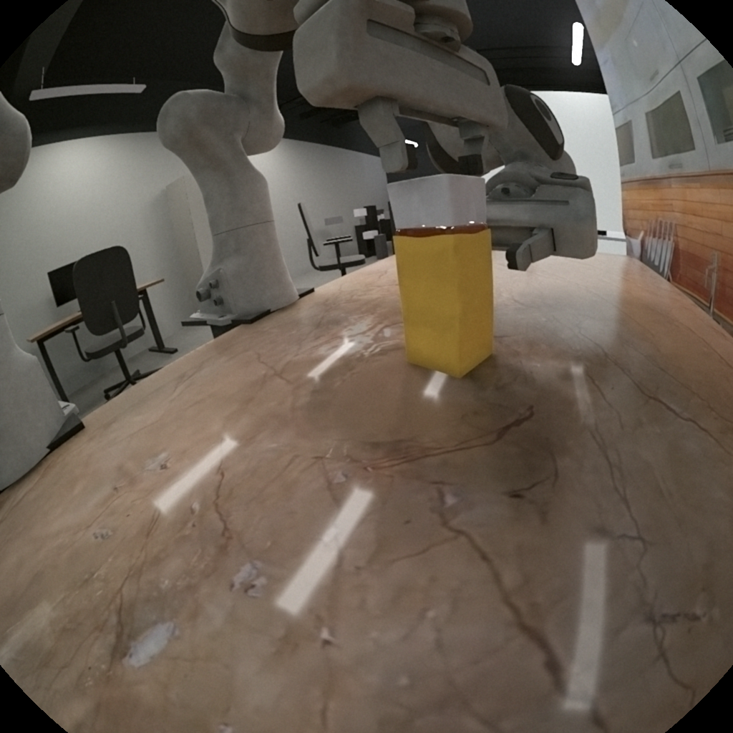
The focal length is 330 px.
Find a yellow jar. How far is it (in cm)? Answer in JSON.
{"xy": [448, 304], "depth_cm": 21.6}
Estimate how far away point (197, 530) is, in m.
0.135
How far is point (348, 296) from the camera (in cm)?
51.0
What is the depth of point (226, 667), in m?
0.073
